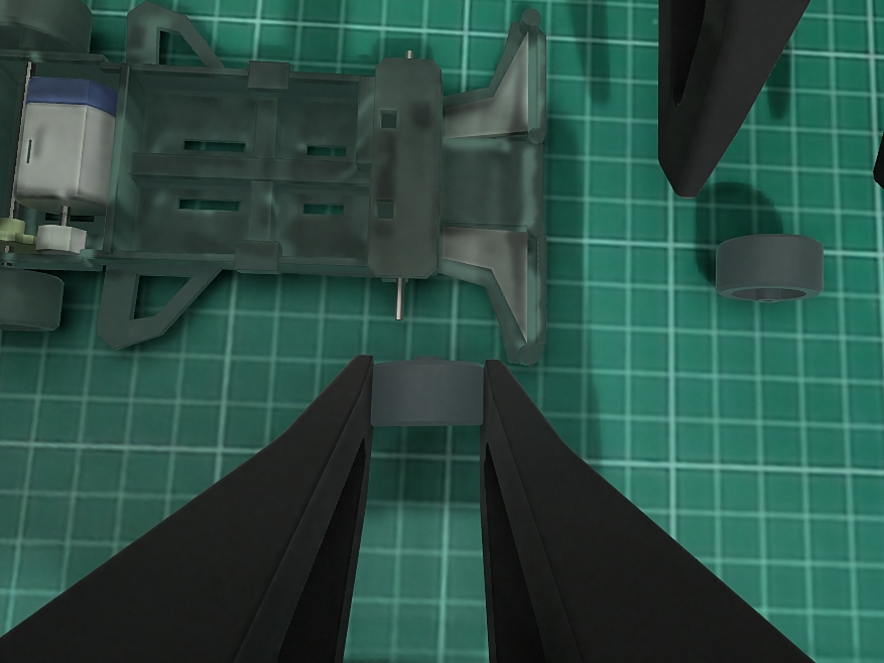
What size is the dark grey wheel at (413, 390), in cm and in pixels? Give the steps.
Physical size ≈ 1.9 cm
Opposite edges: (372, 390), (482, 390)
Size in pixels = 482 − 372 = 110 px
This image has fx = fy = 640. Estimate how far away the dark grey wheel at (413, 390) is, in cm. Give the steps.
Depth = focal length × physical size / size in pixels = 640 × 1.9 / 110 = 11.1 cm
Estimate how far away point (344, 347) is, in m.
0.145
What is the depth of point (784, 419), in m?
0.146
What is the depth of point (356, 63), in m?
0.155
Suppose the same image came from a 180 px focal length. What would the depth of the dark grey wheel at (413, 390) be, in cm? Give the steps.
Depth = focal length × physical size / size in pixels = 180 × 1.9 / 110 = 3.1 cm
